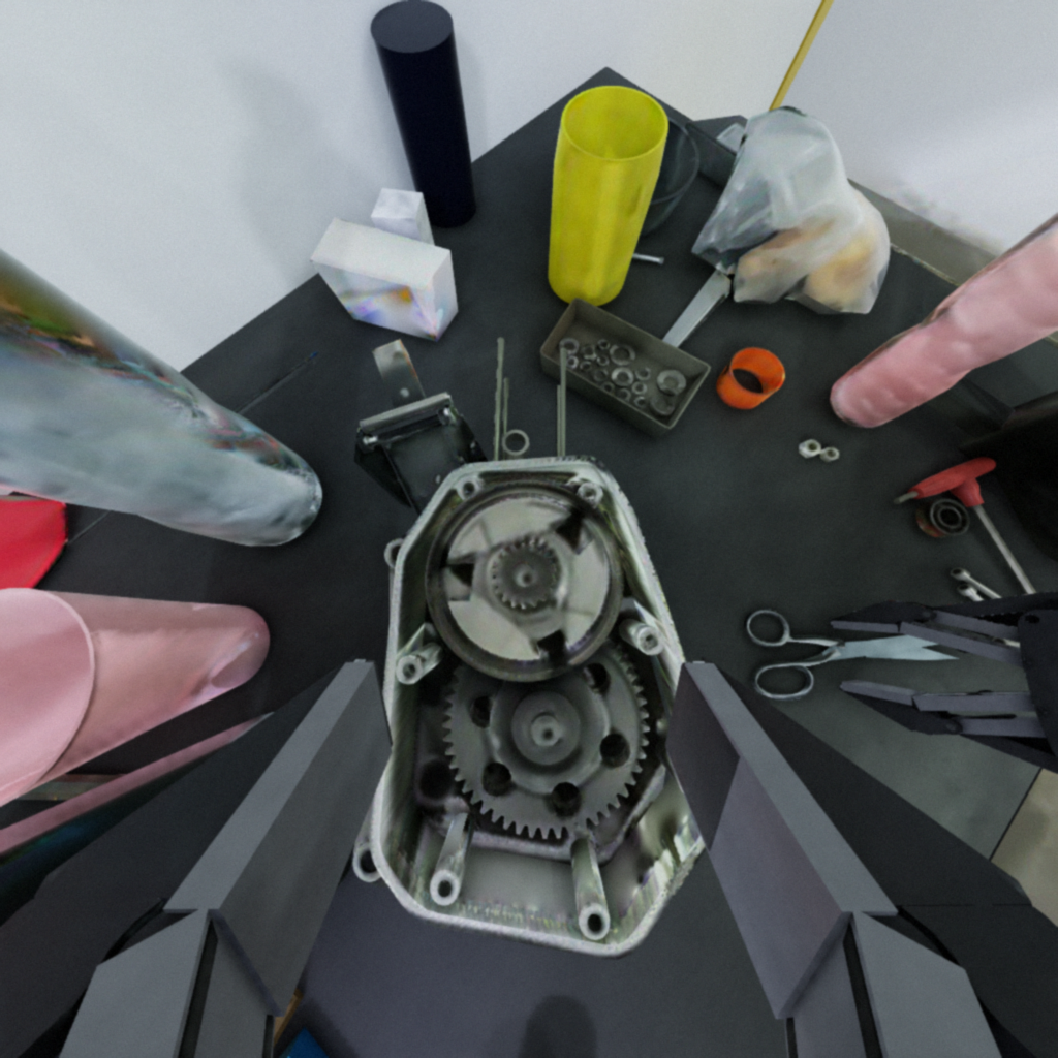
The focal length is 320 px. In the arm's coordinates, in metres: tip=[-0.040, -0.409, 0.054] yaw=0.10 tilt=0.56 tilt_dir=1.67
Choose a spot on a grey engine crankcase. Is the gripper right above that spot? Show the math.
Grey engine crankcase: at (487, 685)
Where the gripper would land: (529, 650)
Error right in the picture ≈ -0.019 m
Error up in the picture ≈ -0.018 m
Picture right, in the arm's axes = (cos(yaw), sin(yaw)) = (cos(0.10), sin(0.10)) = (0.995, 0.100)
Picture up, in the arm's axes = (-sin(yaw), cos(yaw)) = (-0.100, 0.995)
Move = error right * picture right + error up * picture up = -0.019 * (0.995, 0.100) + (-0.018) * (-0.100, 0.995) = (-0.017, -0.020) m
Goal = tip + move = (-0.040, -0.409) + (-0.017, -0.020) = (-0.057, -0.429) m
Length of the move = sqrt((-0.017)^2 + (-0.020)^2) = 0.026 m
Lined up (within 0.02 m)? 0.026 >= 0.02, so no
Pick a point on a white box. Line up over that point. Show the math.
White box: at (403, 269)
Where the gripper would land: (529, 650)
Error right in the picture ≈ -0.108 m
Error up in the picture ≈ 0.300 m
Picture right, in the arm's axes = (cos(yaw), sin(yaw)) = (cos(0.10), sin(0.10)) = (0.995, 0.100)
Picture up, in the arm's axes = (-sin(yaw), cos(yaw)) = (-0.100, 0.995)
Move = error right * picture right + error up * picture up = -0.108 * (0.995, 0.100) + 0.300 * (-0.100, 0.995) = (-0.137, 0.288) m
Goal = tip + move = (-0.040, -0.409) + (-0.137, 0.288) = (-0.177, -0.121) m
Length of the move = sqrt((-0.137)^2 + 0.288^2) = 0.319 m
Lined up before moving (within 0.02 m)? 0.319 >= 0.02, so no
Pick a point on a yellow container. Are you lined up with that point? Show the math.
Yellow container: at (617, 142)
Where the gripper would land: (529, 650)
Error right in the picture ≈ 0.076 m
Error up in the picture ≈ 0.394 m
Picture right, in the arm's axes = (cos(yaw), sin(yaw)) = (cos(0.10), sin(0.10)) = (0.995, 0.100)
Picture up, in the arm's axes = (-sin(yaw), cos(yaw)) = (-0.100, 0.995)
Move = error right * picture right + error up * picture up = 0.076 * (0.995, 0.100) + 0.394 * (-0.100, 0.995) = (0.036, 0.400) m
Goal = tip + move = (-0.040, -0.409) + (0.036, 0.400) = (-0.004, -0.009) m
Length of the move = sqrt(0.036^2 + 0.400^2) = 0.402 m
Lined up (within 0.02 m)? 0.402 >= 0.02, so no
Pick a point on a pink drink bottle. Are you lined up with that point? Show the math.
Pink drink bottle: at (929, 353)
Where the gripper would land: (529, 650)
Error right in the picture ≈ 0.305 m
Error up in the picture ≈ 0.201 m
Picture right, in the arm's axes = (cos(yaw), sin(yaw)) = (cos(0.10), sin(0.10)) = (0.995, 0.100)
Picture up, in the arm's axes = (-sin(yaw), cos(yaw)) = (-0.100, 0.995)
Move = error right * picture right + error up * picture up = 0.305 * (0.995, 0.100) + 0.201 * (-0.100, 0.995) = (0.283, 0.230) m
Goal = tip + move = (-0.040, -0.409) + (0.283, 0.230) = (0.243, -0.179) m
Length of the move = sqrt(0.283^2 + 0.230^2) = 0.365 m
Lined up (within 0.02 m)? 0.365 >= 0.02, so no
